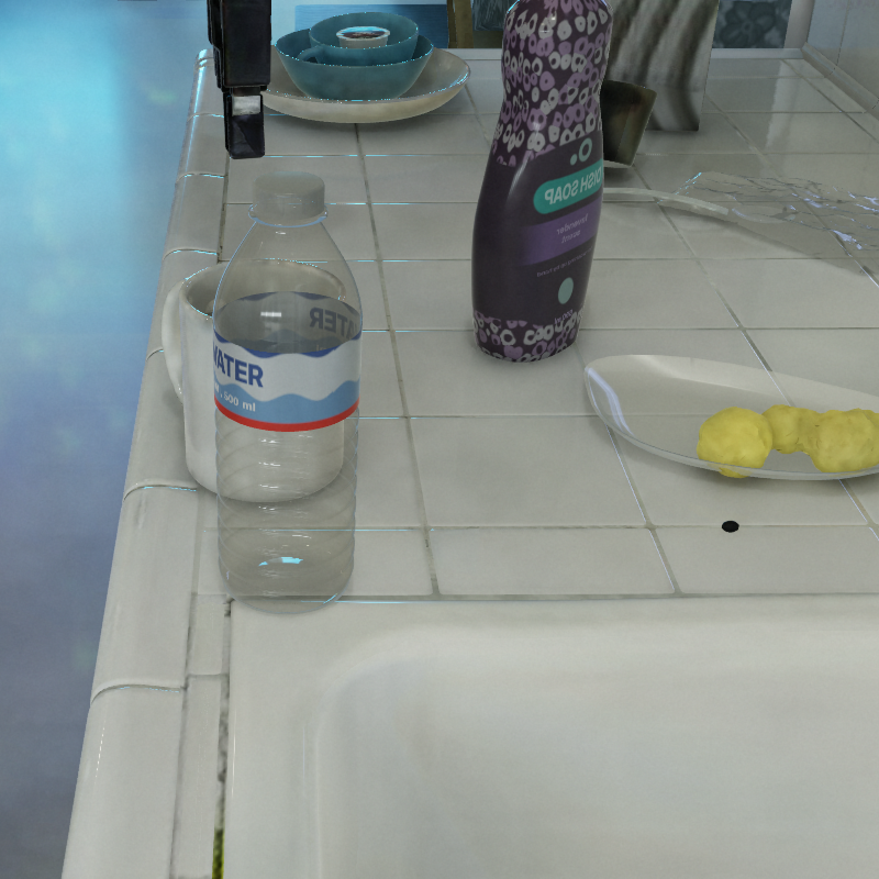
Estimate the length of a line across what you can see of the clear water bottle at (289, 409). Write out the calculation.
Actual span ≈ 6.1 cm
Edge pixels: (215, 409), (359, 409)
Apparent span = 359 - 215 = 144 px
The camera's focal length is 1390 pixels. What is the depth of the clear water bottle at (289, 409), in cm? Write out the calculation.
Distance = focal length × actual span / apparent span = 1390 × 6.1 / 144 = 58.9 cm
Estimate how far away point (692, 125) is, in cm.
121.4
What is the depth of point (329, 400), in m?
0.572
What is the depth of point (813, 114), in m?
1.261
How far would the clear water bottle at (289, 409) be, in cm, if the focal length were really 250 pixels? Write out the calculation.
Distance = focal length × actual span / apparent span = 250 × 6.1 / 144 = 10.6 cm
